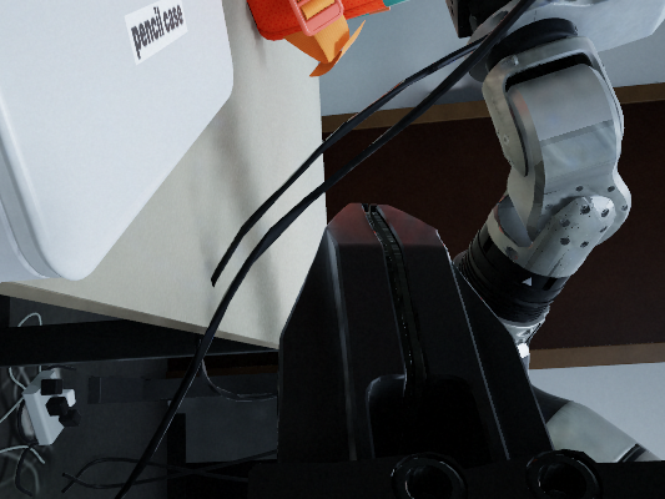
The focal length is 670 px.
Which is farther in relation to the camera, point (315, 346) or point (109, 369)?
point (109, 369)

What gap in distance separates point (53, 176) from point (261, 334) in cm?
32.9

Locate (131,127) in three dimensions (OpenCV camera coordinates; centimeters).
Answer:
(-5.7, -3.5, 19.1)

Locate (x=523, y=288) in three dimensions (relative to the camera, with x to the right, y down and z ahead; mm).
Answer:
(109, 22, 385)

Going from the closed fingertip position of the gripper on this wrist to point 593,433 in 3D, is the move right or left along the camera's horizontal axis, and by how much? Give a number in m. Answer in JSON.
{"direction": "right", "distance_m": 0.145}

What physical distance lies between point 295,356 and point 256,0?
45.8cm

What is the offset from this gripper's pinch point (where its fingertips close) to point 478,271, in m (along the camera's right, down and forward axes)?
(0.080, 0.020, 0.271)

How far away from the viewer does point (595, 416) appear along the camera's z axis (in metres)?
0.41

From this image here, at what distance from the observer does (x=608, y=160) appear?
327 mm

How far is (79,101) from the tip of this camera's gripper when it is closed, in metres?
0.08

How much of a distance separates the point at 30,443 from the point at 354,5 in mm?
1365

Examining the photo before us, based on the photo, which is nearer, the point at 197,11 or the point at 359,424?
the point at 359,424

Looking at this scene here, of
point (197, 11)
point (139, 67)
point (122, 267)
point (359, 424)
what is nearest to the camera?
point (359, 424)

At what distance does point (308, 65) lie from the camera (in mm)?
852

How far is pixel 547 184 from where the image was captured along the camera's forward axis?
33.5 centimetres

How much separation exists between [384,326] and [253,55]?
461 mm

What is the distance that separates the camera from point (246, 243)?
0.44m

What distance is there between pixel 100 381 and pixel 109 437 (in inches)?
8.29

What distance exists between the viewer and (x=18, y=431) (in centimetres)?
148.4

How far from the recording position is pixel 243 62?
476 millimetres

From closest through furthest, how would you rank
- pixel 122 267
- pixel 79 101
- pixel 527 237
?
pixel 79 101
pixel 122 267
pixel 527 237

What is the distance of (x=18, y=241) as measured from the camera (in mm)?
145

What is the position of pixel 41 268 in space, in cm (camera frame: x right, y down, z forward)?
(-6.5, 0.4, 15.0)

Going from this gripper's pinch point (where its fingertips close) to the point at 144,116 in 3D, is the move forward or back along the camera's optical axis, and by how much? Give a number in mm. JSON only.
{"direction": "forward", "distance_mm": 72}

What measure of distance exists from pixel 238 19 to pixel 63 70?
1.114 ft

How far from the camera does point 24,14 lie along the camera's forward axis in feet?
0.46

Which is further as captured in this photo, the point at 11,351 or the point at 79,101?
the point at 11,351
